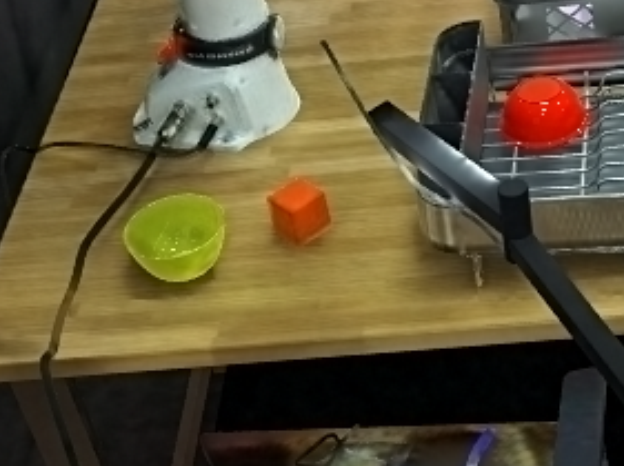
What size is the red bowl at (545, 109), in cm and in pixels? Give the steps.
Real size ≈ 10.3 cm
Edge pixels: (502, 112), (587, 112)
Apparent size = 587 − 502 = 85 px
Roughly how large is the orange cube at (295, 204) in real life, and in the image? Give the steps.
Real size ≈ 7.1 cm
Edge pixels: (284, 186), (315, 237)
Apparent size = √((315 − 284)² + (237 − 186)²) = 60 px
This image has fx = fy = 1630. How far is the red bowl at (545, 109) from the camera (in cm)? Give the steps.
Distance from the camera = focal length × real size / apparent size = 1630 × 10.3 / 85 = 197.5 cm
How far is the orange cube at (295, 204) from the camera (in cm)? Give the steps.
Distance from the camera = focal length × real size / apparent size = 1630 × 7.1 / 60 = 192.9 cm
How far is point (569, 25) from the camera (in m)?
2.221
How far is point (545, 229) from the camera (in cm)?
176.5
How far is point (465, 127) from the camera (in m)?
1.800
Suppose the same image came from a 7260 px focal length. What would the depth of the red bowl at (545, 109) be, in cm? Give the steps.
Distance from the camera = focal length × real size / apparent size = 7260 × 10.3 / 85 = 879.7 cm
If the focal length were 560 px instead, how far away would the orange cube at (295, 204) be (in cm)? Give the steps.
Distance from the camera = focal length × real size / apparent size = 560 × 7.1 / 60 = 66.3 cm
